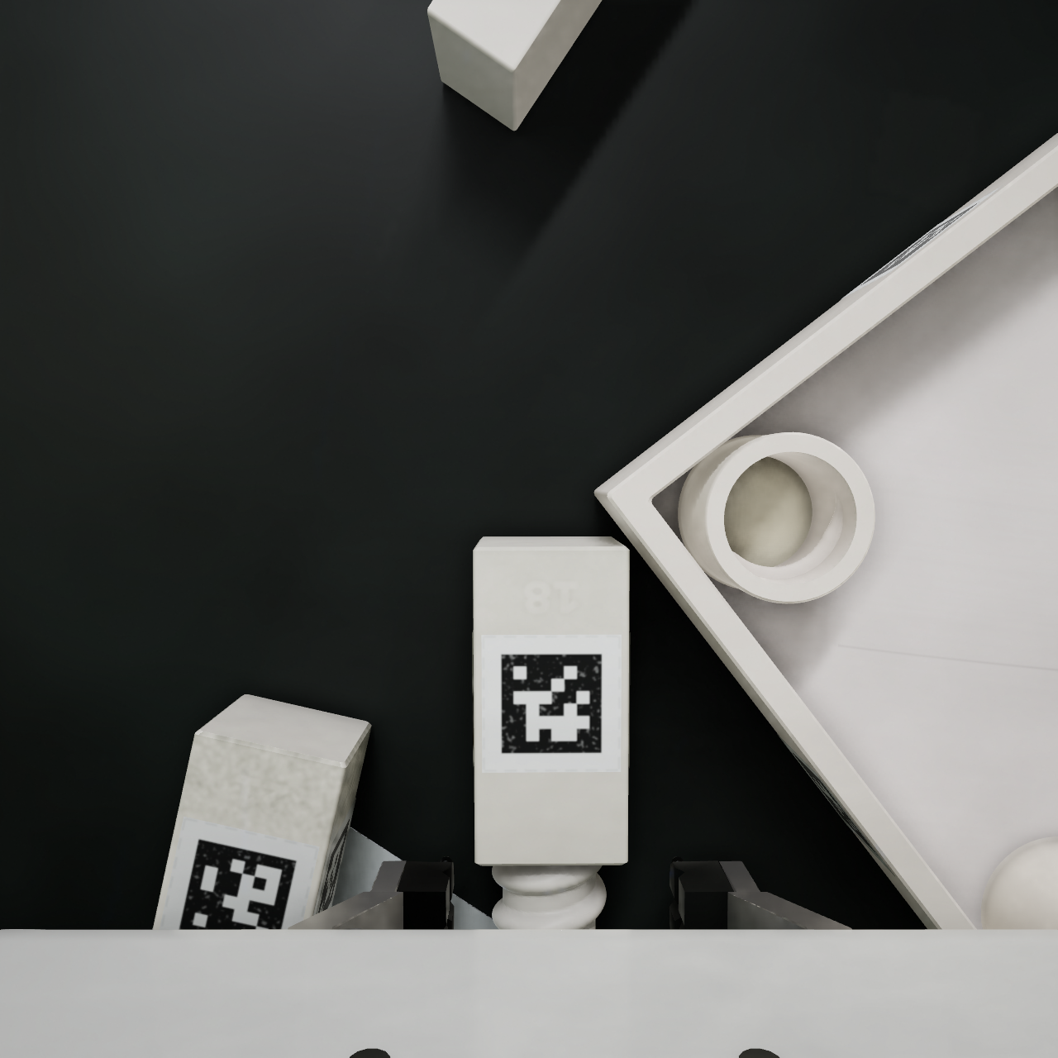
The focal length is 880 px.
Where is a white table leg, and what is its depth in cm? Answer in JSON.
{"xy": [531, 597], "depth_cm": 16.8}
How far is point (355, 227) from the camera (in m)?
0.193
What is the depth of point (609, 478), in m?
0.197
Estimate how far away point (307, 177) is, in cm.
19.2
